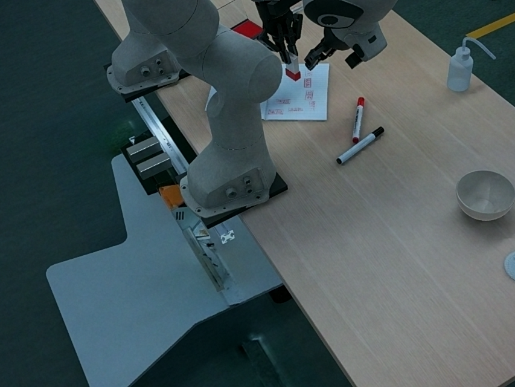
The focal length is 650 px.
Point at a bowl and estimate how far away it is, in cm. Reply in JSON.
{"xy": [486, 199], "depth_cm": 137.1}
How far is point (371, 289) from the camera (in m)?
1.27
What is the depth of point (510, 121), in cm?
151.8
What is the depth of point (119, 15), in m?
1.99
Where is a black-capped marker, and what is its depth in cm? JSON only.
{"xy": [342, 159], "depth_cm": 148.3}
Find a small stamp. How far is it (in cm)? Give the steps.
Pixel: (292, 72)
Opposite edges: (290, 52), (293, 80)
Apparent span = sqrt((293 - 290)**2 + (80 - 52)**2) = 28 px
True span ~ 7.2 cm
Distance from the camera = focal length * true span / apparent span = 650 * 7.2 / 28 = 167.1 cm
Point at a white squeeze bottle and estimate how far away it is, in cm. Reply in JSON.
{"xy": [458, 81], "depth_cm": 157.5}
